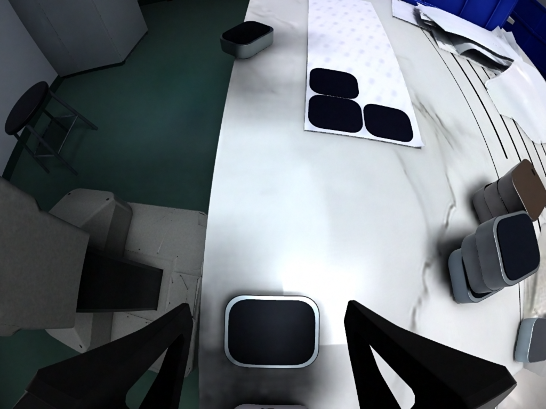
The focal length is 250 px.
Q1. distance camera the white paper sheet located at (517, 103)
Measure in m. Just the number.
A1. 0.233

Q2. Taking depth into account, what's the distance between the white paper sheet located at (517, 103) and the white backing sheet located at (345, 39), in m? Just the number.
A2. 0.305

Q3. between the white backing sheet located at (345, 39) and the spot at pixel (228, 73) which is further from camera
A3. spot at pixel (228, 73)

Q4. Which has the larger distance to the camera, the spot at pixel (538, 263) or the spot at pixel (420, 152)?
A4. spot at pixel (420, 152)

